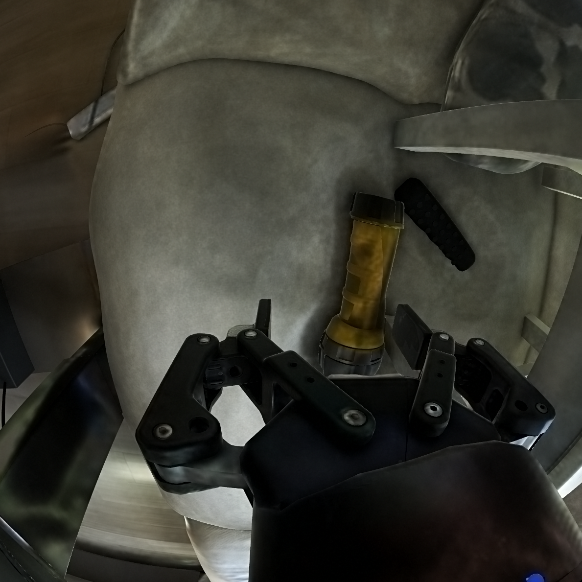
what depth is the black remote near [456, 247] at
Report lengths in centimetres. 31.6cm
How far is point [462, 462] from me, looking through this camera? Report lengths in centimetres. 3.5cm
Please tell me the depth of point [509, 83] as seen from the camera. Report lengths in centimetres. 14.9cm
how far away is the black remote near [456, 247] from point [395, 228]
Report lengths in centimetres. 11.9cm
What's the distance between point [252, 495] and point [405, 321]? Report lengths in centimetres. 11.9cm
